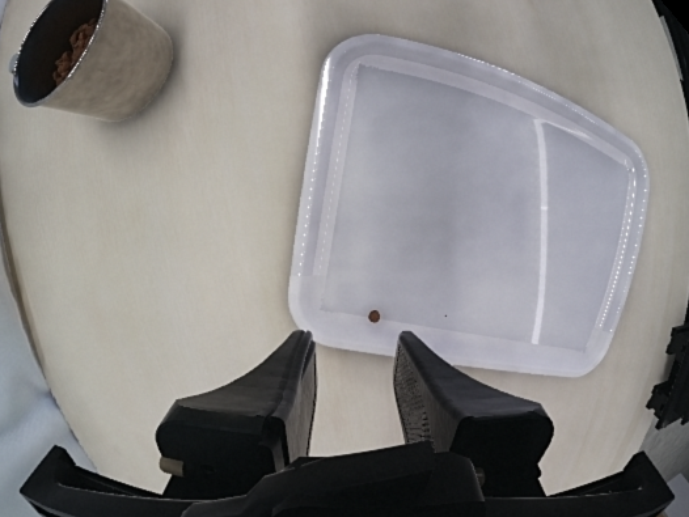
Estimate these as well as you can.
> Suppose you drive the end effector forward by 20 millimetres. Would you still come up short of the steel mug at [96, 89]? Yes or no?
yes
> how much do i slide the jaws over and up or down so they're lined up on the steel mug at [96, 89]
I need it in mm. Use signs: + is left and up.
+140, +131
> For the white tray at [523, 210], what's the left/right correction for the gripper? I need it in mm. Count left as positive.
-110
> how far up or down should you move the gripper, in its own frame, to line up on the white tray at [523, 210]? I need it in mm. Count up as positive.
+56
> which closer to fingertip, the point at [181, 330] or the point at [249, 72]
point at [181, 330]
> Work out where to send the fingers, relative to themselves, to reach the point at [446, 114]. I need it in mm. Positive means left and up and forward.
-55, +109, +83
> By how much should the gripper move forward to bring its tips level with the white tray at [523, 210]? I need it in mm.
78
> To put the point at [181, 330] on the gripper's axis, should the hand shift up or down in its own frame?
down
